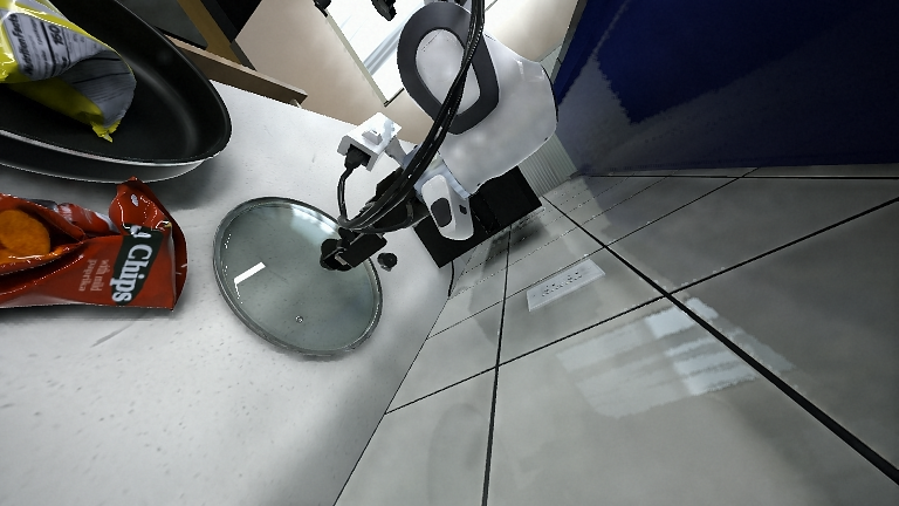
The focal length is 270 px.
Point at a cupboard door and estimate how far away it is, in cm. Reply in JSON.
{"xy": [560, 67], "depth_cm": 68.5}
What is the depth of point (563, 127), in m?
1.241
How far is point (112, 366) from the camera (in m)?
0.223
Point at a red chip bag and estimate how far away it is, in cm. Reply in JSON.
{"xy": [90, 272], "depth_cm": 21.1}
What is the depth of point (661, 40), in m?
0.419
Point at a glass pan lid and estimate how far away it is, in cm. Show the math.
Location: (292, 240)
Endpoints: (232, 208), (357, 346)
Apparent size = sqrt((357 - 232)^2 + (346 - 208)^2) = 186 px
Actual size ≈ 26.3 cm
Distance = focal length * actual size / apparent size = 270 * 26.3 / 186 = 38.2 cm
